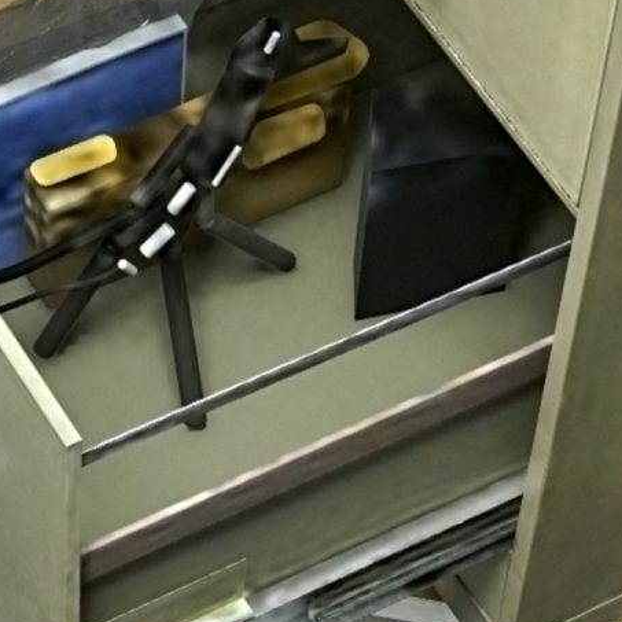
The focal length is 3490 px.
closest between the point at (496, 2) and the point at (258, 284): The point at (496, 2).
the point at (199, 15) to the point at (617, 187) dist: 0.4 m.
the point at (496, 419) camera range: 1.9 m.
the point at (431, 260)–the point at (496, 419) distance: 0.2 m.
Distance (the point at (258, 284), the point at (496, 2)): 0.4 m.
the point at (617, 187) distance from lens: 1.8 m.
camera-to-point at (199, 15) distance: 2.1 m.
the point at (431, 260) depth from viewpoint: 2.1 m.
